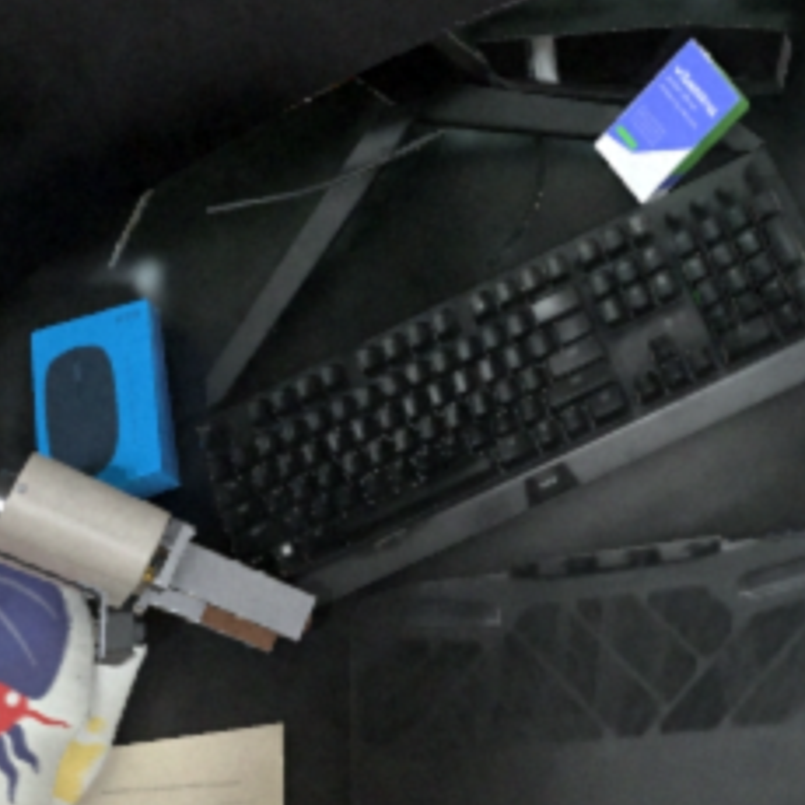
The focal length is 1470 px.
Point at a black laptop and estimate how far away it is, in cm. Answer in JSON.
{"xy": [512, 799], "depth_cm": 86.3}
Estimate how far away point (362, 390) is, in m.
0.98
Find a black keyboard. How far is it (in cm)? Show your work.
Location: (645, 351)
Edge pixels: (471, 291), (567, 489)
Size in pixels = sqrt((567 - 471)**2 + (489 - 291)**2) = 220 px
Real size ~ 14.6 cm
Depth = focal length * real size / size in pixels = 1470 * 14.6 / 220 = 97.6 cm
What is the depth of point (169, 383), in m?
1.08
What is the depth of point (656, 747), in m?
0.85
